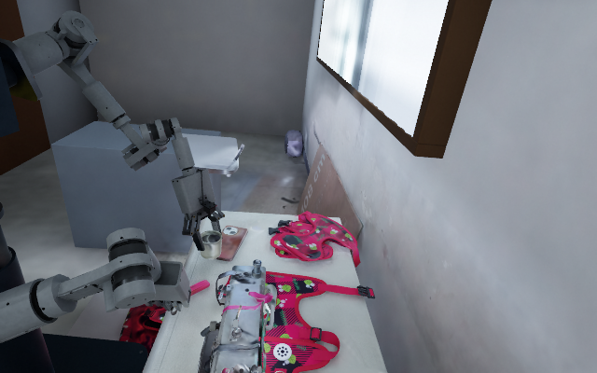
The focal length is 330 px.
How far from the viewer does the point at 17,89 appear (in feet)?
2.658

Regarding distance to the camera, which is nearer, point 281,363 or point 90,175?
point 281,363

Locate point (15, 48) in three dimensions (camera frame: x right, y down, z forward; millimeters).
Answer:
(-624, -303, 733)

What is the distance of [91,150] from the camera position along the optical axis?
182.1cm

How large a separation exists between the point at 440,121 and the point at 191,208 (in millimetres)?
667

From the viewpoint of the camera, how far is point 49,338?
4.077 feet

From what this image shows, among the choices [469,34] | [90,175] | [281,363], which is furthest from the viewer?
[90,175]

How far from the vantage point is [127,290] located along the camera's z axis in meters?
0.392

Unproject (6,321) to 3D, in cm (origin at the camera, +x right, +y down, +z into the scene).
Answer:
(-33.3, 15.4, 38.0)

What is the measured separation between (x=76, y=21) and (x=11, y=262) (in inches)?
24.75

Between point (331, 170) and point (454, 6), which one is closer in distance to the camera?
point (454, 6)

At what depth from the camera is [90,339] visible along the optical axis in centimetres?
125.3

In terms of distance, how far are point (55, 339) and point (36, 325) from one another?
1.108 m

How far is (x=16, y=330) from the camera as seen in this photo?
387 mm

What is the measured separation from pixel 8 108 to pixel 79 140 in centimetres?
129.9

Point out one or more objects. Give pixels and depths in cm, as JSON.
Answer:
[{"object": "harness", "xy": [304, 228], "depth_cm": 113.3}, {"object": "grey sewing machine", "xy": [242, 299], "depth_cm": 55.8}, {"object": "cream mug", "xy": [212, 247], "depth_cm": 90.5}]

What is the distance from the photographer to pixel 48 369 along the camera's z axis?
0.962 metres

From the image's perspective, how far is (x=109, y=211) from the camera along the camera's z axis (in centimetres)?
199.0
